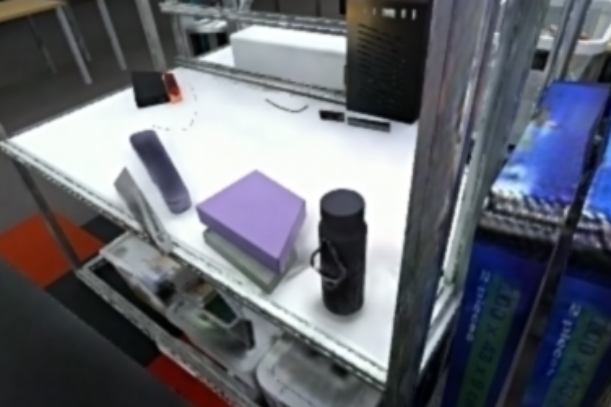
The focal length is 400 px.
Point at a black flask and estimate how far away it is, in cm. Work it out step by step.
Pixel: (346, 290)
Opposite edges: (313, 251), (365, 253)
Size in pixels = sqrt((365 - 313)^2 + (253 - 251)^2) = 52 px
True size ≈ 8.3 cm
Distance from the camera = focal length * true size / size in pixels = 400 * 8.3 / 52 = 63.8 cm
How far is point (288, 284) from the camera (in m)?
0.80
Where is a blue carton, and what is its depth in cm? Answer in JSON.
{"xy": [486, 329], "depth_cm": 61.6}
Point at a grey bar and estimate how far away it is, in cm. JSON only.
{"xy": [134, 201], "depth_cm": 100.3}
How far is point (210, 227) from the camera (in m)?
0.89
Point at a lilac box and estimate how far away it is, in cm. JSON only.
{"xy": [265, 215], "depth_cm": 84.0}
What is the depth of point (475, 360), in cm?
66.4
